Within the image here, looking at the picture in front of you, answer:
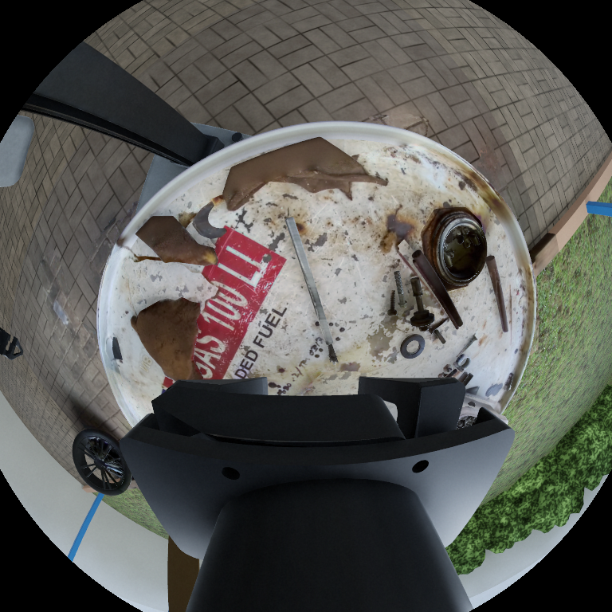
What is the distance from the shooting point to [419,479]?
40 mm

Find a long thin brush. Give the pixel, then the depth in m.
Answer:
[324, 324], 0.215 m

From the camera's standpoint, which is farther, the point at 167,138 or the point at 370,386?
the point at 167,138

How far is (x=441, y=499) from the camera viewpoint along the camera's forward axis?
4.1 cm

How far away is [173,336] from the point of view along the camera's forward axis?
207 mm

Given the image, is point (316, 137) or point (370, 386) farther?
point (316, 137)

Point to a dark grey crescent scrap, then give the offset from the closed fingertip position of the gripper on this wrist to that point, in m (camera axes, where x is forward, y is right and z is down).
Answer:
(205, 230), offset (0.047, -0.093, -0.117)

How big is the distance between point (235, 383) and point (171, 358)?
0.172 meters

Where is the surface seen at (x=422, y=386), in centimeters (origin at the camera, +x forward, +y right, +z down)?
(6.7, 3.7, 2.6)

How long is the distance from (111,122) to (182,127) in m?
0.255

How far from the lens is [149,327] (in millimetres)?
205

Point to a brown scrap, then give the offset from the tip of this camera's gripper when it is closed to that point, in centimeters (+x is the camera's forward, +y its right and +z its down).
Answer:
(321, 163), offset (2.9, 0.8, -16.8)

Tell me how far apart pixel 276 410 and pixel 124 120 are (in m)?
0.549

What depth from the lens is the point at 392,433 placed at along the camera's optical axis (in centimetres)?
4.5

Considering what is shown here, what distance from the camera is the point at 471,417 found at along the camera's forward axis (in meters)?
0.244

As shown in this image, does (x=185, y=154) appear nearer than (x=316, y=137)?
No

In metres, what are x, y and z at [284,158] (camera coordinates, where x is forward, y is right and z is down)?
(0.171, -0.017, -0.122)

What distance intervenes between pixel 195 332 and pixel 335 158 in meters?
0.200

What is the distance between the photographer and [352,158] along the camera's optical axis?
0.567ft

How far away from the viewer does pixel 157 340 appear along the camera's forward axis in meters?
0.208
